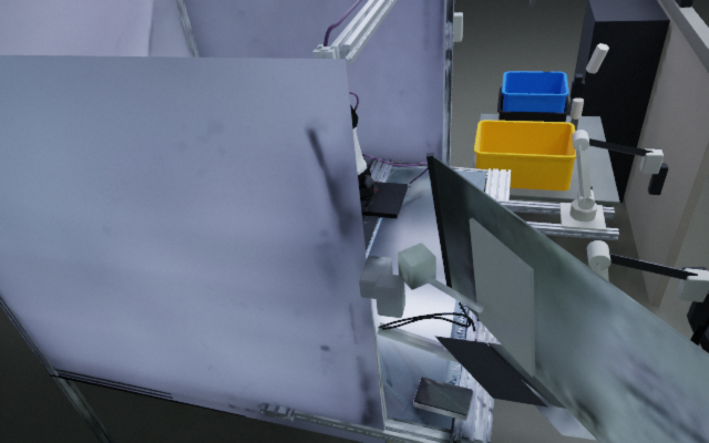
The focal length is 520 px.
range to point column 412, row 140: 2.19 m
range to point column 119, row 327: 1.33 m
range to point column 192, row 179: 0.94 m
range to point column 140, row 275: 1.17 m
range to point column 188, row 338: 1.27 m
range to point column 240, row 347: 1.24 m
